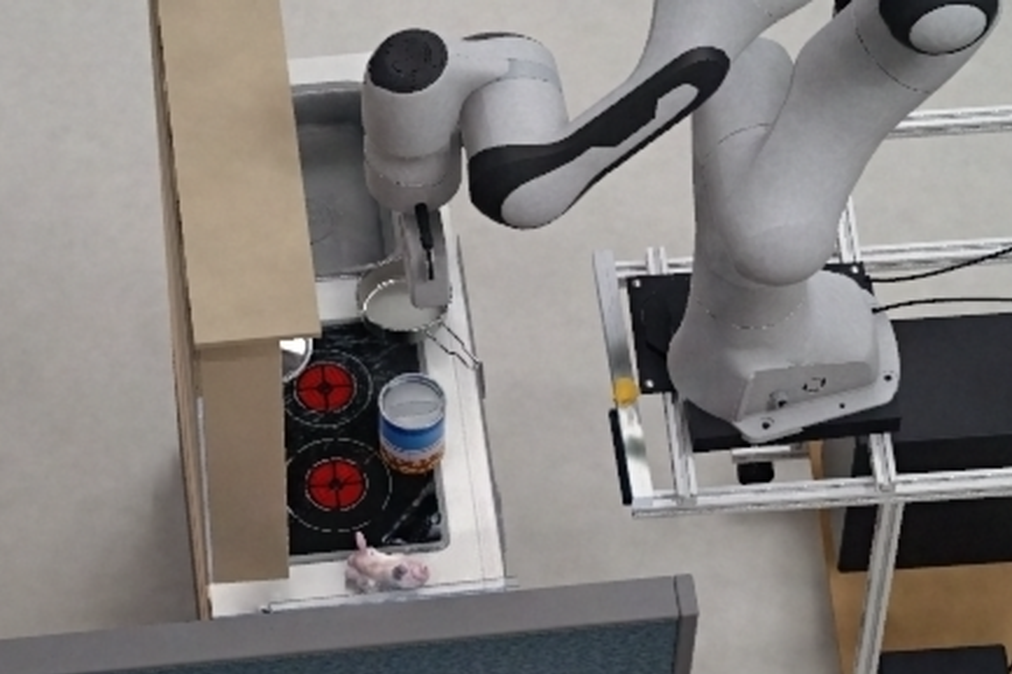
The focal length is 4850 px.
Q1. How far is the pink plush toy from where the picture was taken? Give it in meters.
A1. Maybe 4.62 m.

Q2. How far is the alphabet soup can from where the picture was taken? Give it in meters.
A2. Maybe 4.66 m.

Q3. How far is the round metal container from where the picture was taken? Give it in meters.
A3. Maybe 4.83 m.

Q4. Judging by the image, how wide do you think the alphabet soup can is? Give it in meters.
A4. Just about 0.06 m.

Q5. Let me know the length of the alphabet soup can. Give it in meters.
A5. Probably 0.10 m.

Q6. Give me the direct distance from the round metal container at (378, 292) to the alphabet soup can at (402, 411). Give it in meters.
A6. I'd say 0.20 m.

